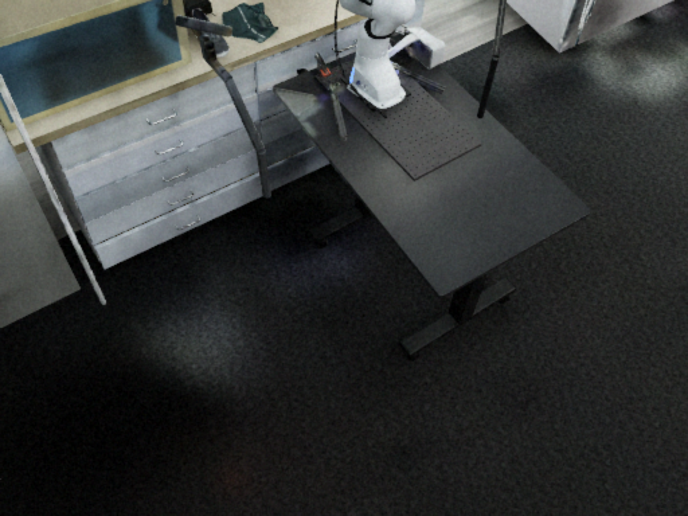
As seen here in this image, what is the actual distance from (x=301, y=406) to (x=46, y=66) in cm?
148.1

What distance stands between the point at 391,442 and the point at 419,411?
0.167 m

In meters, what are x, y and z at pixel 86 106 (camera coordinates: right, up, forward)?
(-0.854, 0.502, 2.399)

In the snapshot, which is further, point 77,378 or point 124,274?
point 124,274

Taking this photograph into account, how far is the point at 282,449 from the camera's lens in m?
2.663

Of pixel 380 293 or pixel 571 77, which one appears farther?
pixel 571 77

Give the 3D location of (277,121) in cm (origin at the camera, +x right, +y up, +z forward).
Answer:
(-26.9, 55.2, 292.5)

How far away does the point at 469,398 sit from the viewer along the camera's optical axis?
110.44 inches

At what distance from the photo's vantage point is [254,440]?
2.679 m

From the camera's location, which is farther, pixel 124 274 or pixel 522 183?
pixel 124 274

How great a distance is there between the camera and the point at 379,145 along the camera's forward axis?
2522 mm

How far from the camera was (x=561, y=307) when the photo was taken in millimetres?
3057

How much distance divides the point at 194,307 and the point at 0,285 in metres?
0.732

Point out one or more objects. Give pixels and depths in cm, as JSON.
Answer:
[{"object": "teal cloth", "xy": [250, 27], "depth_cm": 261.7}, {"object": "cabinet drawer", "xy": [156, 117], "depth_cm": 256.3}]

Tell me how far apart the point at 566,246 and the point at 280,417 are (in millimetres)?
1487

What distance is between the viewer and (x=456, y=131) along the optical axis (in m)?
2.558

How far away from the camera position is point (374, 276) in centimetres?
311.0

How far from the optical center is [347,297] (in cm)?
304.4
